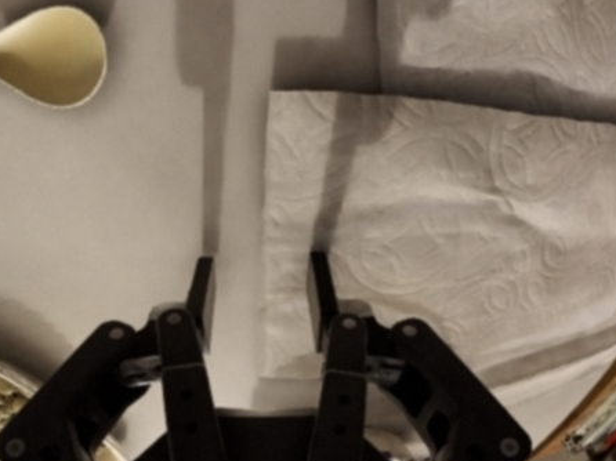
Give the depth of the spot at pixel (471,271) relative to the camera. 17.1 cm
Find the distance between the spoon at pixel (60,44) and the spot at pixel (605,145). 24.3 cm
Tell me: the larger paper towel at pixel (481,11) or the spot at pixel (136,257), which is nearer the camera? the larger paper towel at pixel (481,11)
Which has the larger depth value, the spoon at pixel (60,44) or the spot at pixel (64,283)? the spot at pixel (64,283)
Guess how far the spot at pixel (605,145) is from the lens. 14.0 cm
